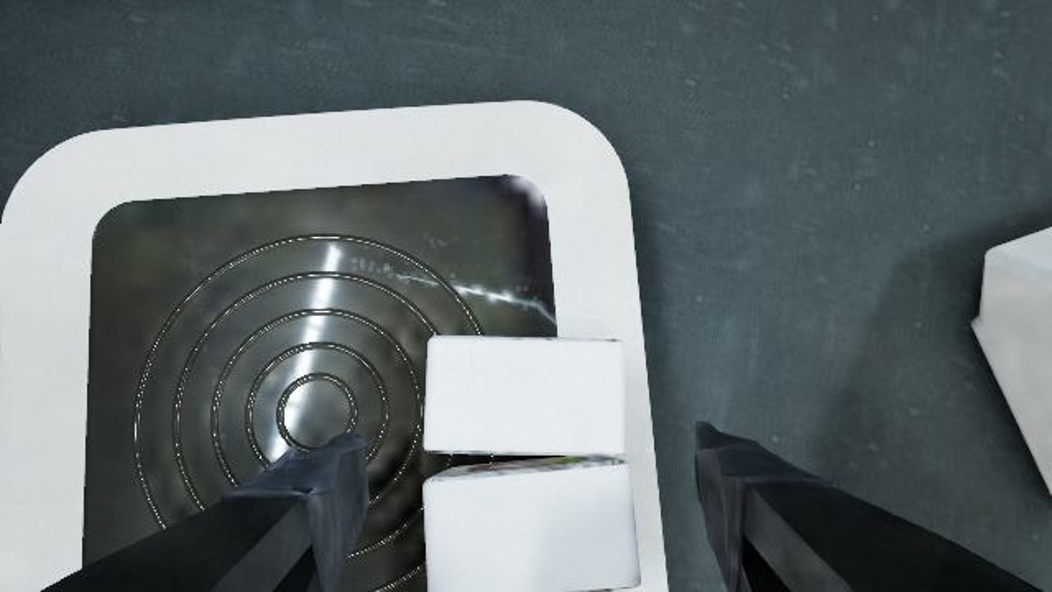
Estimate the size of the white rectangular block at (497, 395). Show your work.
Actual size ≈ 3.6 cm
Edge pixels: (426, 394), (624, 397)
Size in the image = √((624 - 426)² + (397 - 394)²) = 198 px
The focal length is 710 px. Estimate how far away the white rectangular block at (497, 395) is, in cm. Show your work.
Depth = focal length · actual size / size in the image = 710 · 3.6 / 198 = 12.9 cm
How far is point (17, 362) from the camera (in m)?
0.170
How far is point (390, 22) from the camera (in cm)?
22.0
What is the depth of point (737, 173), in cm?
21.2
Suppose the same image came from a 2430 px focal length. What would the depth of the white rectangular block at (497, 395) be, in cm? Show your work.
Depth = focal length · actual size / size in the image = 2430 · 3.6 / 198 = 44.2 cm
